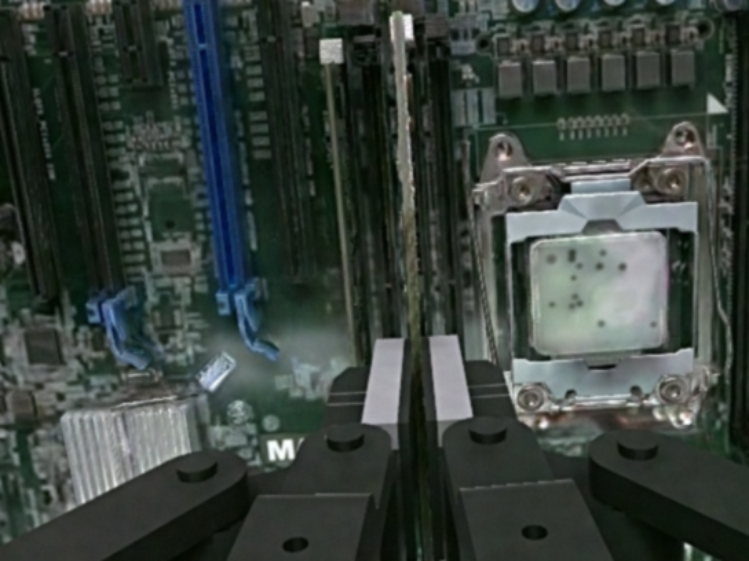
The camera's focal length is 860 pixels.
Tell me the width of the silver cpu chip at (607,318) in the real world.
=> The width across the silver cpu chip at (607,318) works out to 45 mm.
What's the z-distance of the silver cpu chip at (607,318) from the camera?
=> In this image, the depth of the silver cpu chip at (607,318) is roughly 274 mm.
